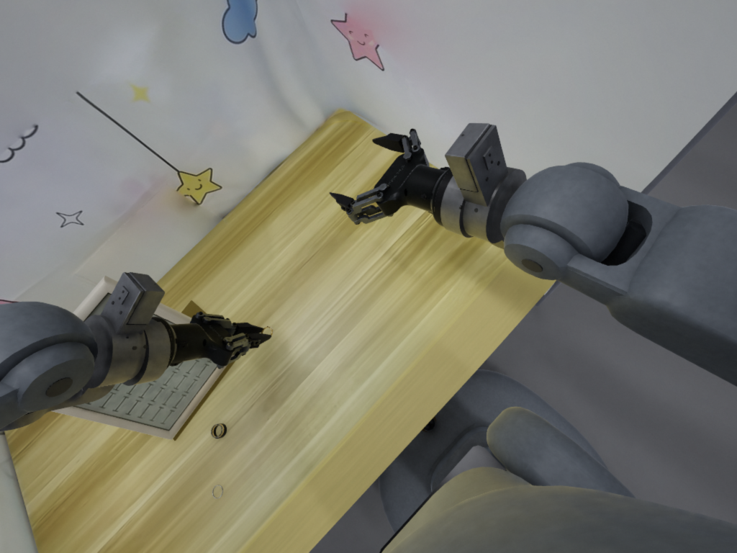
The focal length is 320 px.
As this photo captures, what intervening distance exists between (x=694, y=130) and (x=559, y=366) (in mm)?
1034

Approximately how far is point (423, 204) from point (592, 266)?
17.8 centimetres

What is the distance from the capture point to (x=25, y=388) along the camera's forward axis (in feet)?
0.837

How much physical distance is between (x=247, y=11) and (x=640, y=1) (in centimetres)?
54.4

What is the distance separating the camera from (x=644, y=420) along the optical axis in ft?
3.343

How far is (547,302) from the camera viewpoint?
121.0 cm

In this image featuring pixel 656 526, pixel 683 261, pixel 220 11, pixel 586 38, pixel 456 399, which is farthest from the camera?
pixel 456 399

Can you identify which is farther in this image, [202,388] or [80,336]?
[202,388]

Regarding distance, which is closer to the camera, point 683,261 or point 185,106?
point 683,261

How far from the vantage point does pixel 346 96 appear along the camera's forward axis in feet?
2.297

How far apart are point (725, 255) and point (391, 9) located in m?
0.444

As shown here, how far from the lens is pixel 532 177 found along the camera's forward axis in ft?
0.921

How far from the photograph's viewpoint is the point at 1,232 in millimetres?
489

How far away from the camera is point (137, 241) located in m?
0.626

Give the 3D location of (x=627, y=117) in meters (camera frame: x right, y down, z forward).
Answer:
(0.253, -0.155, 0.311)

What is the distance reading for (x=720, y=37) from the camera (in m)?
0.226

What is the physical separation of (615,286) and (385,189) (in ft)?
0.819

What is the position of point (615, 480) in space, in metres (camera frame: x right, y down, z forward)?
(0.189, 0.157, 0.245)

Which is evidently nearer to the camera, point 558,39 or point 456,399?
point 558,39

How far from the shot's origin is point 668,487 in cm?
95.1

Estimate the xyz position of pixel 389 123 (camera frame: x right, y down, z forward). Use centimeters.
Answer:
(4.5, -32.1, 66.9)

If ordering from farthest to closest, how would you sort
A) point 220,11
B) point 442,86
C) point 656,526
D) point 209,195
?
point 209,195 > point 220,11 > point 442,86 > point 656,526

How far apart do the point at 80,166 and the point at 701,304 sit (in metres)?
0.752
